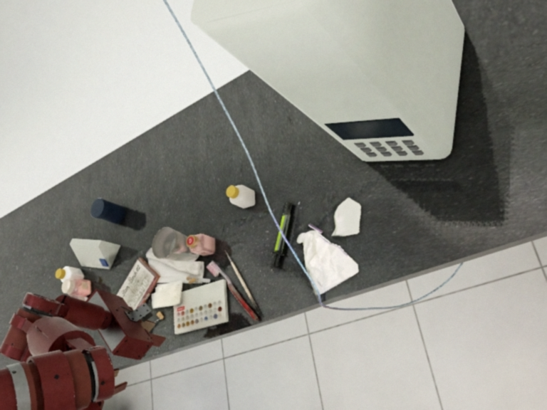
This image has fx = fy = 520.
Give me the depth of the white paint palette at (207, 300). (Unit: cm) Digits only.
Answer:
114.6
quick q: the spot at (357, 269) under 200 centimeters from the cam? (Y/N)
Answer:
Y.
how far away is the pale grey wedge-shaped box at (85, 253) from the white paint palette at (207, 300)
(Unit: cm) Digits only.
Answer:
44.0
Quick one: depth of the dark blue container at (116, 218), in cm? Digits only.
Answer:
138.0
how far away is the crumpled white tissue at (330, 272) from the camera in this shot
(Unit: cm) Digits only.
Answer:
100.1
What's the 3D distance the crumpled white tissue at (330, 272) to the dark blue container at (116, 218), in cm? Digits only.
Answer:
66.0
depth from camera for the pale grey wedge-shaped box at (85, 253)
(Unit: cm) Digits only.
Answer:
138.6
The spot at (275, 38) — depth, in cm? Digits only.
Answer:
63.3
